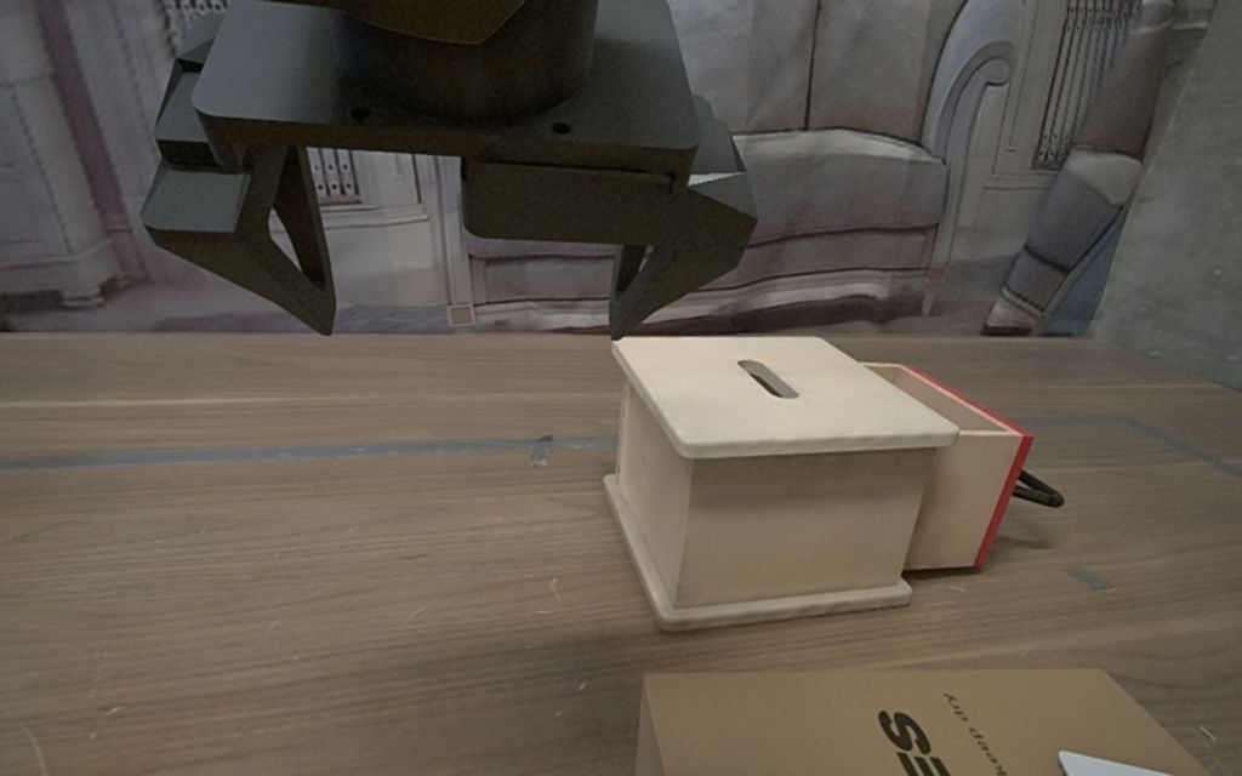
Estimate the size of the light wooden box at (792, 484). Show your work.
Actual span: about 20.4 cm
Opposite edges: (603, 484), (926, 484)
Span in pixels = 926 - 603 = 323 px
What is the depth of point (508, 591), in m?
0.370
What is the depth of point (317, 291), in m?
0.208
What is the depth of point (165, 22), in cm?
58.7
